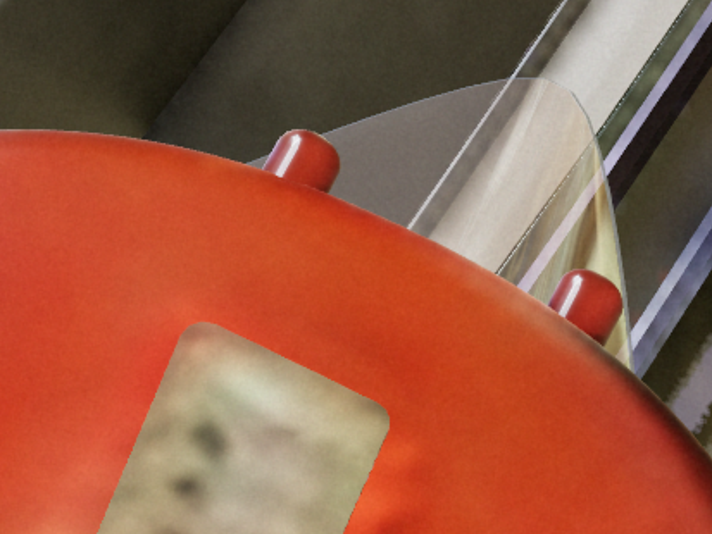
**Question:** camera to pixel column 306, row 348 distance pls
(in metres) Reply in plain English.
**Answer:** Around 0.448 metres.

**Question:** Please tell me the depth of pixel column 197, row 121 as seen from the camera. (in metres) Reply in plain English.
**Answer:** Roughly 0.707 metres.

**Question:** For this image, determine the depth of pixel column 307, row 193. (in metres) Reply in plain English.
**Answer:** The camera is 0.457 metres from pixel column 307, row 193.

**Question:** In this picture, how far from the camera is pixel column 206, row 355? (in metres) Reply in plain English.
**Answer:** Somewhere near 0.446 metres.

**Question:** Is pixel column 106, row 257 nearer to the camera than pixel column 118, row 119, or the other way round? Reply in plain English.
**Answer:** Pretty sure it's pixel column 106, row 257.

**Question:** Next, the distance between pixel column 321, row 521 and pixel column 206, row 355. (in metres) Reply in plain English.
**Answer:** It's about 0.019 metres.

**Question:** How far off is pixel column 306, row 348 from pixel column 106, row 257? (in metres) Reply in plain English.
**Answer:** About 0.020 metres, straight-line.

